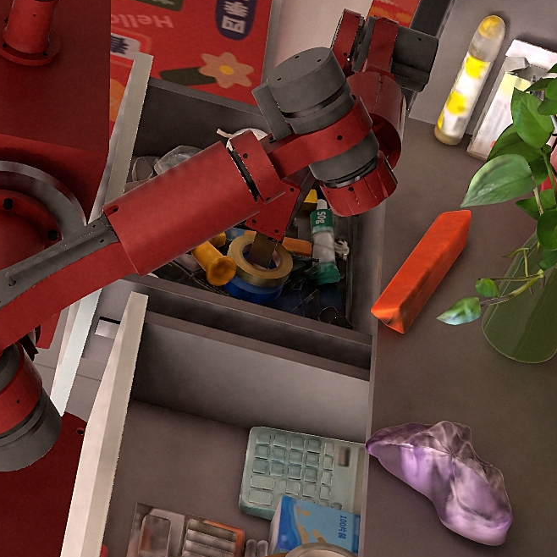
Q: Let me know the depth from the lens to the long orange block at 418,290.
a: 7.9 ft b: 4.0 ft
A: a
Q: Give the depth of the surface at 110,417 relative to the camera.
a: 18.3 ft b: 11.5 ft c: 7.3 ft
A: c
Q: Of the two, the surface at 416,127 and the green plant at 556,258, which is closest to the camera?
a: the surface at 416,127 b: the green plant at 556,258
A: b
